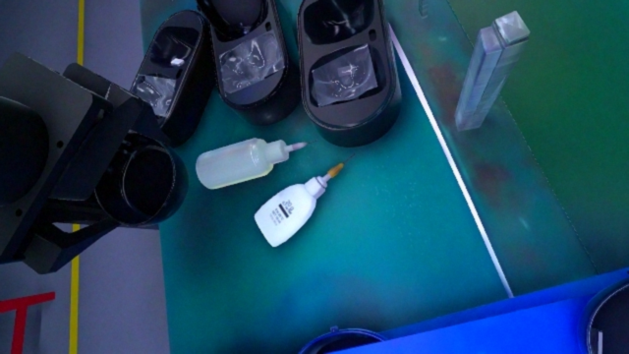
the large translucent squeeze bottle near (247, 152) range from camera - 27.7 cm.
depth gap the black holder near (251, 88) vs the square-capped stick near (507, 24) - 14.6 cm.
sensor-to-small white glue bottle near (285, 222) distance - 27.3 cm.
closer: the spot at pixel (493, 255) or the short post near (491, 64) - The short post near (491, 64).
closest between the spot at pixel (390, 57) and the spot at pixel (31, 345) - The spot at pixel (390, 57).
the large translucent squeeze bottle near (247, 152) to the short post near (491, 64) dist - 20.7 cm.
